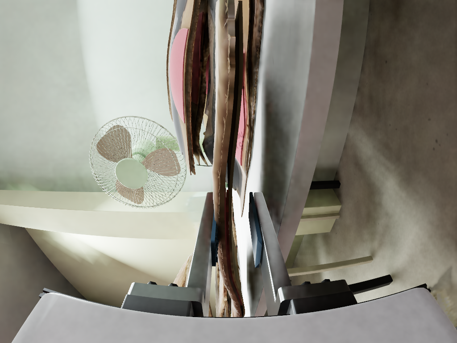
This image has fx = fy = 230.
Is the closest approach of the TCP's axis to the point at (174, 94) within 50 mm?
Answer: no
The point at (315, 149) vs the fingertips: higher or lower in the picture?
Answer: higher
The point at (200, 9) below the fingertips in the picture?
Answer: no
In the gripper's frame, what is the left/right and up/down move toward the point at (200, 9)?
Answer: left: 45 mm, then up: 194 mm
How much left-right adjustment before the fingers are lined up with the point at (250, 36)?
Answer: right: 14 mm
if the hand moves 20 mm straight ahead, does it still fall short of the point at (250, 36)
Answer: yes
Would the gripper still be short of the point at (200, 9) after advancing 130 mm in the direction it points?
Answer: yes
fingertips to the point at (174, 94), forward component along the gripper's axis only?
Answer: 205 mm
